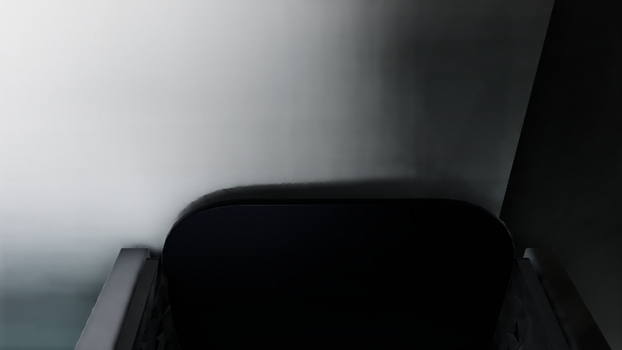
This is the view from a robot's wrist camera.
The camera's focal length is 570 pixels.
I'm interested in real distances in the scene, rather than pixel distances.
The distance from point column 87, row 326 to point column 317, row 227 is 3.3 cm.
Point column 307, row 216 and point column 279, row 68 sit about 2.1 cm from each other.
Going straight from point column 206, row 42 to point column 165, row 234 covers 3.1 cm.
In camera coordinates, point column 279, row 68 has a depth of 7.1 cm.
From where the picture was taken, point column 307, row 216 is about 7.8 cm away.
